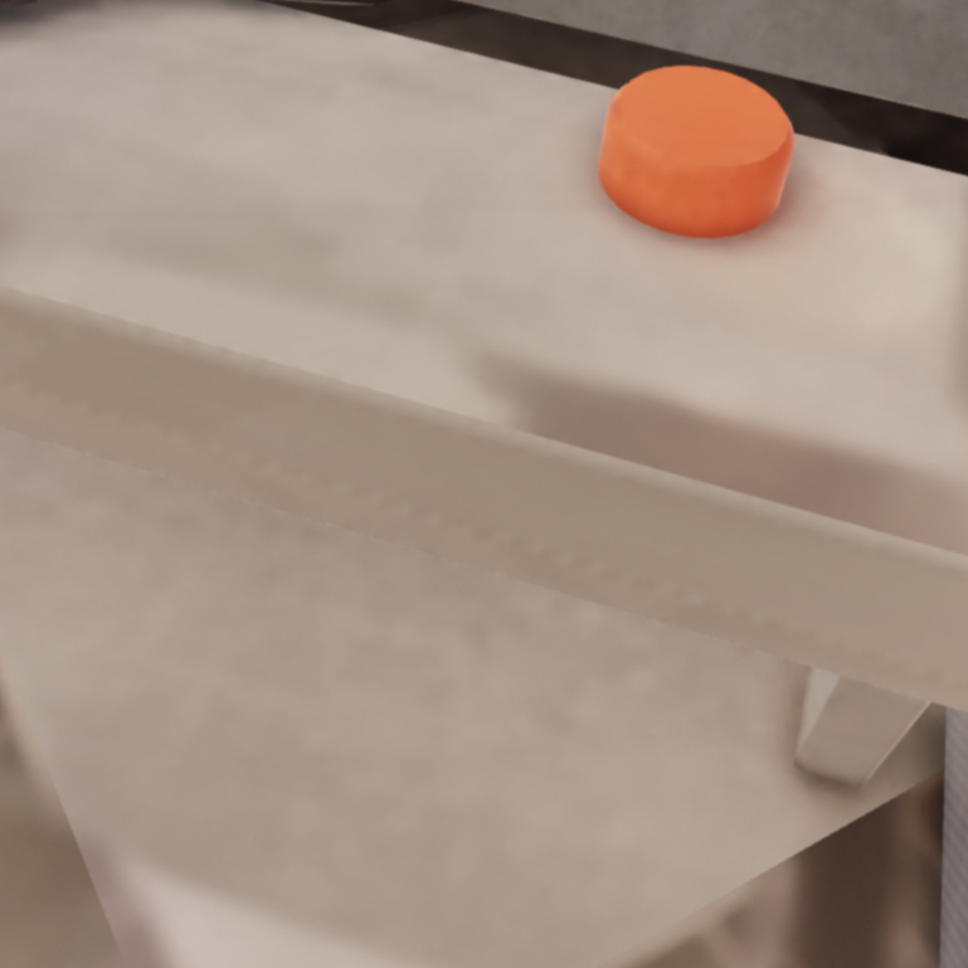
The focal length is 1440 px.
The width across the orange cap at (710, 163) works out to 2.8 centimeters.
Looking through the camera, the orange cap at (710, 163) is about 20.5 centimeters away.
